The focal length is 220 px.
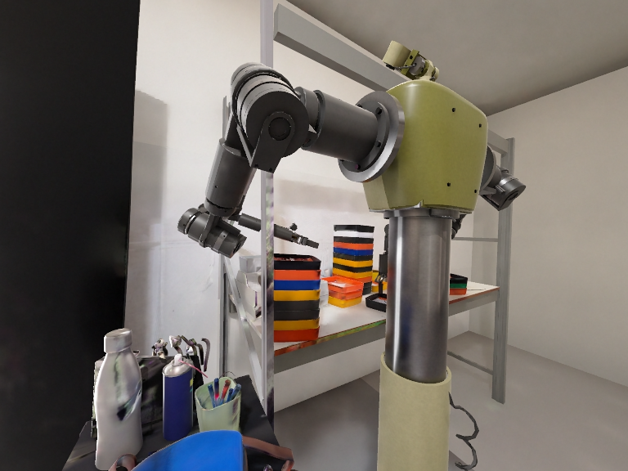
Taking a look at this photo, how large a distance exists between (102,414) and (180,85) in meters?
1.437

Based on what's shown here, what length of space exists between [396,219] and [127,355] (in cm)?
60.6

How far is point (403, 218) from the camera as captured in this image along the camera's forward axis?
501 mm

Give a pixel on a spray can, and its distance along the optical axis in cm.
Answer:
(178, 374), 44.9 cm

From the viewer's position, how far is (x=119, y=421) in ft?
1.308

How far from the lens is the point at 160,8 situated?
3.787 feet

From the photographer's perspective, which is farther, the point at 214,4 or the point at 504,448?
the point at 504,448

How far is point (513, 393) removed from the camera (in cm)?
185.1

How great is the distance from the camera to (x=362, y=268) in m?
1.391

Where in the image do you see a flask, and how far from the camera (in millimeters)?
(117, 370), 399 millimeters

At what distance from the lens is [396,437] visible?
49.7 centimetres

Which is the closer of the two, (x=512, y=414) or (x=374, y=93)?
(x=374, y=93)

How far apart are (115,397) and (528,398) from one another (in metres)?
2.708

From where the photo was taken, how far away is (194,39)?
4.060ft

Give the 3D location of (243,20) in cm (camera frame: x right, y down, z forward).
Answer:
(-43.3, -131.5, 137.1)

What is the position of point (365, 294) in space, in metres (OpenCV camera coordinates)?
(0.325, 0.377, 1.424)

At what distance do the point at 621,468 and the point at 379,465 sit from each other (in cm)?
189.1

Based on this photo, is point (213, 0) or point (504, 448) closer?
point (213, 0)

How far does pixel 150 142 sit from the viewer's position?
3.778 feet
